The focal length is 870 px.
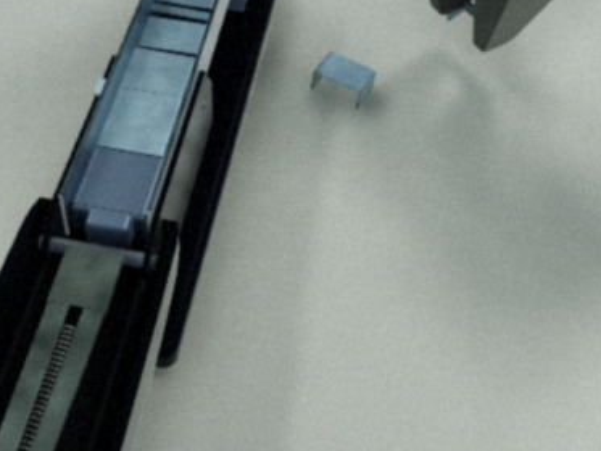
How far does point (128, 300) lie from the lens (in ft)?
0.50

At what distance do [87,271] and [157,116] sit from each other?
3.6cm

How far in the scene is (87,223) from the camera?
146 mm

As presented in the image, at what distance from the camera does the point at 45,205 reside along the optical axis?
0.489ft

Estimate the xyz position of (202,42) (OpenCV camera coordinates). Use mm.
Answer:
(-19, -36, 170)

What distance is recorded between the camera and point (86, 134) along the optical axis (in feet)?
0.50

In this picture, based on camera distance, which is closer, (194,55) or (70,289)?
(70,289)

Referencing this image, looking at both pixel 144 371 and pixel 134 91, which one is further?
pixel 134 91

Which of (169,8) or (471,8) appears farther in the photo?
(471,8)

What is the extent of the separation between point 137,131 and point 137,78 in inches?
0.56

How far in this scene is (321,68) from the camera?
20.9cm

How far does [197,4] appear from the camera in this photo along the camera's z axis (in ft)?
0.61

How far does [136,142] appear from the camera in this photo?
0.16 meters

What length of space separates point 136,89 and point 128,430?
0.228ft

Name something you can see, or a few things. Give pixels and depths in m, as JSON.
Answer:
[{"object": "black stapler", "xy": [92, 313], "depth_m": 0.138}, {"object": "blue-grey u-shaped bracket", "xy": [350, 76], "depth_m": 0.209}]

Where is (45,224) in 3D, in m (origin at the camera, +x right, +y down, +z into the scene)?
(-0.042, 0.000, 0.145)

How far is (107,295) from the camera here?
0.14 metres
